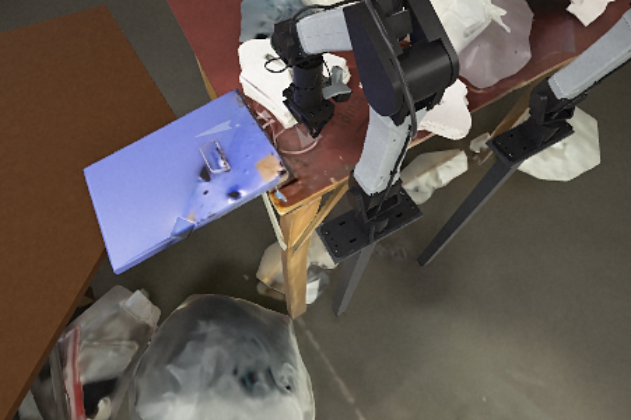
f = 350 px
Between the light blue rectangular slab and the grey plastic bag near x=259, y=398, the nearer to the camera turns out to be the light blue rectangular slab.
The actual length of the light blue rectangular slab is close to 38.0 centimetres.
